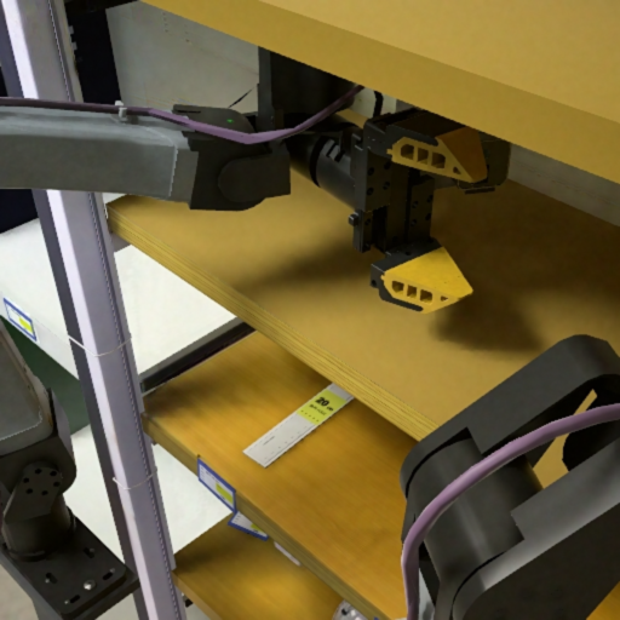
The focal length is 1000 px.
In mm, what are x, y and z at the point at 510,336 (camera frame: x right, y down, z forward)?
(156, 20, 784)

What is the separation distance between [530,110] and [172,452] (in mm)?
735

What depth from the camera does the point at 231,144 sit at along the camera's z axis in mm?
745

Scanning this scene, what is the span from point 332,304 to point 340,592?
0.297m

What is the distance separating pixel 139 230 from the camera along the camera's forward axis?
93.0 centimetres

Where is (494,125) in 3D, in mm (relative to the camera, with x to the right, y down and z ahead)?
(88, -88, 478)

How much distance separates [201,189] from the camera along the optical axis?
759mm

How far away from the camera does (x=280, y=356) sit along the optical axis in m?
1.189

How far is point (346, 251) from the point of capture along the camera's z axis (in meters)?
0.884

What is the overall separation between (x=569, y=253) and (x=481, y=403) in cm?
43.2

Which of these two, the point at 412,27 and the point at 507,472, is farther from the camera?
the point at 412,27

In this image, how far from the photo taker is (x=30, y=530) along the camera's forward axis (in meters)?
0.909

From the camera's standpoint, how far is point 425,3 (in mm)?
548

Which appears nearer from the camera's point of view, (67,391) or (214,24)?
(214,24)

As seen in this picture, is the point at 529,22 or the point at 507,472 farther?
the point at 529,22

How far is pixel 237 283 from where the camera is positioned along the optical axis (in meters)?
0.850

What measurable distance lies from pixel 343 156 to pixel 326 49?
0.208 m
